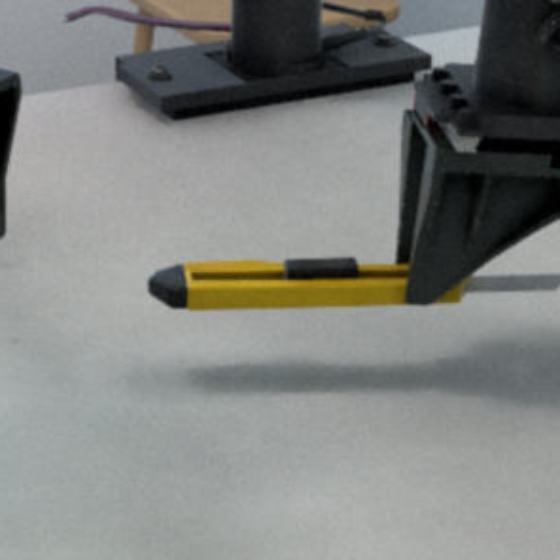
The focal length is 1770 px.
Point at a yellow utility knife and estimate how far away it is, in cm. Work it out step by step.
Location: (222, 286)
Endpoints: (295, 259), (297, 308)
Span in pixels = √((297 − 295)² + (308 − 259)²) = 49 px
Actual span ≈ 2.3 cm
Depth = focal length × actual span / span in pixels = 1770 × 2.3 / 49 = 83.1 cm
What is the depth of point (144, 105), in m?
1.22
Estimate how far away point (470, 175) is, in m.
0.79
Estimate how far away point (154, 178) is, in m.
1.10
